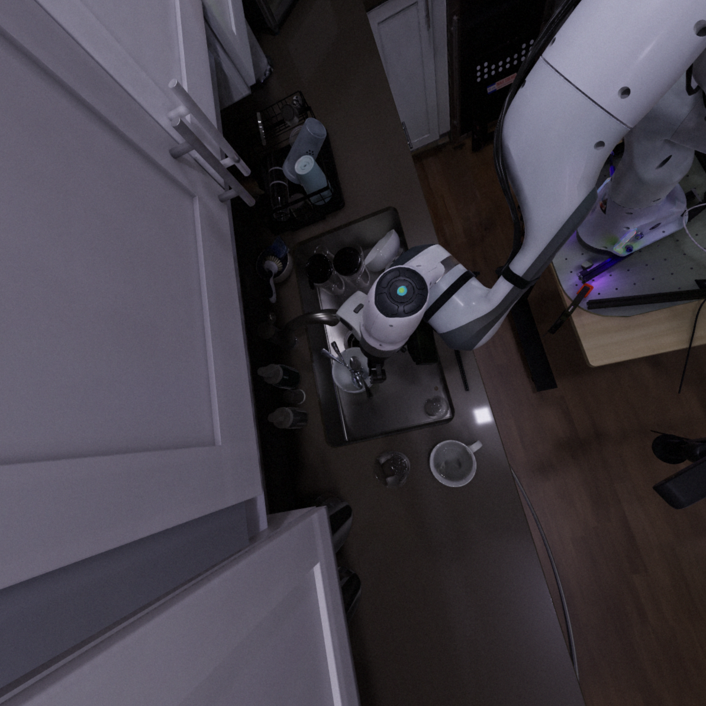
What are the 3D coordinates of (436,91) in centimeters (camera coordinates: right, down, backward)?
(44.6, -139.0, -169.7)

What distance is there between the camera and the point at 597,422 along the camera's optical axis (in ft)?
4.89

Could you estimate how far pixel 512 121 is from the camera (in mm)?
313

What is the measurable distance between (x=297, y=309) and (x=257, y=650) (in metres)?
0.91

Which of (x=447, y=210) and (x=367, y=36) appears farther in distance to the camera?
(x=447, y=210)

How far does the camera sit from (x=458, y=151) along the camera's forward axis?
2.03 m

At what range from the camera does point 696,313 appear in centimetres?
73.8

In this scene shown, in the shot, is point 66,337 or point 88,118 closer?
point 66,337

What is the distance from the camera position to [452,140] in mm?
2027

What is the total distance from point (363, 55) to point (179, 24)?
1.03 m

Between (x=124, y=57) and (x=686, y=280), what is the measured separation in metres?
1.14

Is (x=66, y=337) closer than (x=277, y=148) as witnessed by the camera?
Yes

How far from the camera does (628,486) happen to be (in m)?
1.40

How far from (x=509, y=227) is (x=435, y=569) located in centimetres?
179.1

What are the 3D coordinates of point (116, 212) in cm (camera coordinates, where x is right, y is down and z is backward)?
(-20.3, -12.0, -27.8)

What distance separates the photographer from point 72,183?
0.25 meters

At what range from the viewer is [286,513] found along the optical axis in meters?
0.47

